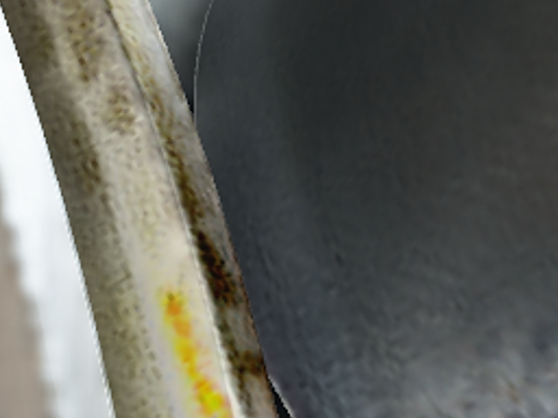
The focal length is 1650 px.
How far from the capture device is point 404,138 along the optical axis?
23.5 centimetres

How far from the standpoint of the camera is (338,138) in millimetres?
245

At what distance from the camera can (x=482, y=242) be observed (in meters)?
0.23

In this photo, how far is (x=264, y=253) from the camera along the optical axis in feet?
0.84

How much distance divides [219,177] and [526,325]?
6.2 cm

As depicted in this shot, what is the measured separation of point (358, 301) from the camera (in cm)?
24.4

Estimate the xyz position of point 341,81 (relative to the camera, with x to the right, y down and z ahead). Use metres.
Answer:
(0.009, -0.019, 0.246)

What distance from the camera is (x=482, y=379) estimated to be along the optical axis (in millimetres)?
235

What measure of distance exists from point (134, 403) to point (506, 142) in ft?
0.20

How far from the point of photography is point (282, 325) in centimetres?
25.5

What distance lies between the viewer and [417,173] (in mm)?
234

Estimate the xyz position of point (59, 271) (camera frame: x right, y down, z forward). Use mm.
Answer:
(-26, 7, 197)

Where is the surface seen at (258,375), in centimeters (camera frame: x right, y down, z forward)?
(-0.3, 2.1, 21.2)

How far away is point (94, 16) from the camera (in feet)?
0.73
